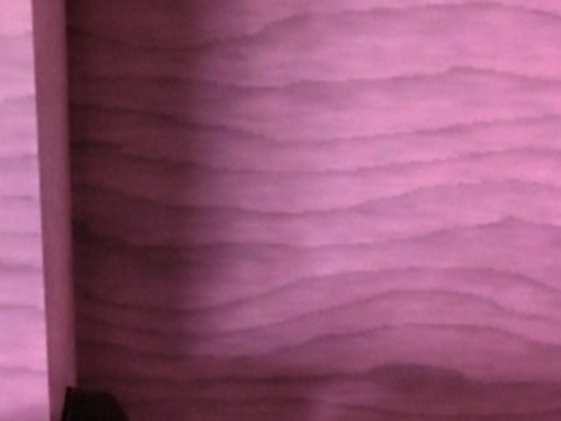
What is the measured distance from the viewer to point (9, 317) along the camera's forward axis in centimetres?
6.3

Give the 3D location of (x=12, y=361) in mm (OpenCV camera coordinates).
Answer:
(-22, 13, 64)

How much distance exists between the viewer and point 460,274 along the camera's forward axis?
0.364 ft

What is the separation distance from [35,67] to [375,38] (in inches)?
1.98

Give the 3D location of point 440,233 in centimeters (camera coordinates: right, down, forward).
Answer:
(2.0, 0.3, 10.8)

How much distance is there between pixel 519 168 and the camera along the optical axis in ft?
0.35

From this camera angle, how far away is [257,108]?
96 mm

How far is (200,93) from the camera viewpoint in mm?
94

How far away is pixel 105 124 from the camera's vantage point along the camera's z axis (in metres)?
0.09

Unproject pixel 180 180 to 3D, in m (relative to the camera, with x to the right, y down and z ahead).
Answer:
(-0.012, -0.004, 0.098)

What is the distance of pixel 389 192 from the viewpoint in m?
0.10

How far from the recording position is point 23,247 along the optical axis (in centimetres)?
6.1

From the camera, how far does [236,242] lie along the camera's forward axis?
0.338ft
